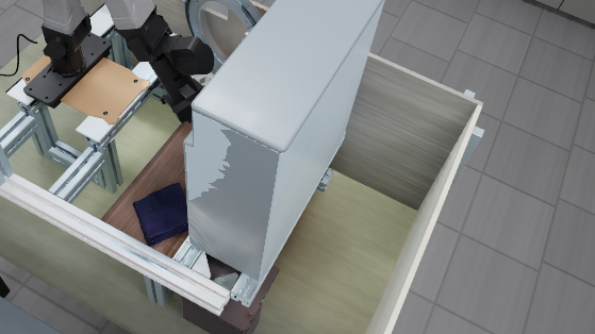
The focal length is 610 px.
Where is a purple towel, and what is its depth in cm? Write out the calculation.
Position in the image: (153, 219)
Endpoints: (153, 191), (173, 236)
Apparent size = sqrt((173 - 153)^2 + (236 - 191)^2) = 49 px
Actual size ≈ 10.4 cm
Distance = focal length * actual size / apparent size = 610 * 10.4 / 49 = 129.5 cm
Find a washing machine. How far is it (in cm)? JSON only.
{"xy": [264, 118], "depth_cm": 79.8}
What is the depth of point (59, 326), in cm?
189.3
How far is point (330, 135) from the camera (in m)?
1.12
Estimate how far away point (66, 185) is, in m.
1.19
